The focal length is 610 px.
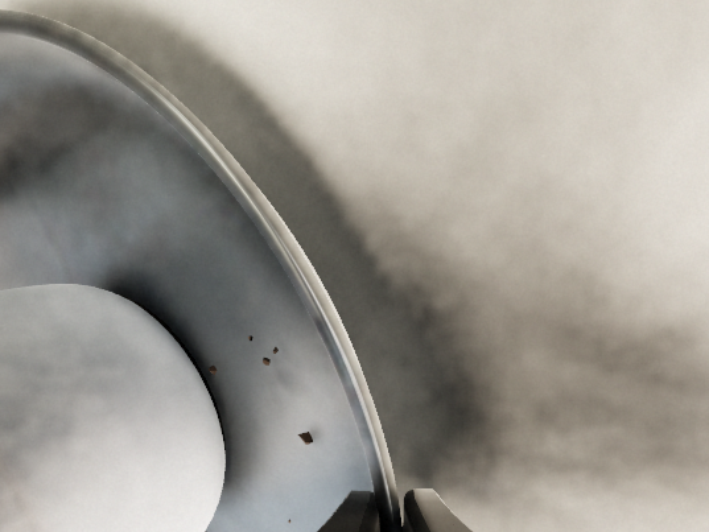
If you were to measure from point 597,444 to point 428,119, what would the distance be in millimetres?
68

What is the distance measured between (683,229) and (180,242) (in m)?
0.11

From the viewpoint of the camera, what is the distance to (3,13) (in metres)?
0.13

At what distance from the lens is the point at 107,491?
12.2cm

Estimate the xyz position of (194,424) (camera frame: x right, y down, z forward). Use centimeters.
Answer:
(-3.7, 3.7, 14.5)

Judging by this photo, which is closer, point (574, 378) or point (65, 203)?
point (574, 378)

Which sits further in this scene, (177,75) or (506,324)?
(177,75)

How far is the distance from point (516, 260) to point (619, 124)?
29 mm

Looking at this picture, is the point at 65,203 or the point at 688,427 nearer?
the point at 688,427

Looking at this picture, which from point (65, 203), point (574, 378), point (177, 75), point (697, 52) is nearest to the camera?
point (697, 52)

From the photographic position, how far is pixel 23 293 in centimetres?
14.6

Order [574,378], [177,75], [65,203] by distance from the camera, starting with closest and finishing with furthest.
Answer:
[574,378], [177,75], [65,203]

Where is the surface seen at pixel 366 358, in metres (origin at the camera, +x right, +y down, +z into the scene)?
(0.003, 0.021, 0.138)

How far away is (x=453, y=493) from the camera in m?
0.14

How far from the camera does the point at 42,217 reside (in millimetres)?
178

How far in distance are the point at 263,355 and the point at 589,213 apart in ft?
0.26

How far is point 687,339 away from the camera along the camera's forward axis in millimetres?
97

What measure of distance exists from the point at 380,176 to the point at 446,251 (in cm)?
2.0

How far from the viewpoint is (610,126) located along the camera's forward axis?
9.3cm

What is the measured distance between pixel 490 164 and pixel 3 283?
0.17 m

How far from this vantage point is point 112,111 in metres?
0.14

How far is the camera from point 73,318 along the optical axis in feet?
0.46

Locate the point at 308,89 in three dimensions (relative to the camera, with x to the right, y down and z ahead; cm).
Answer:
(-0.9, -3.6, 12.4)
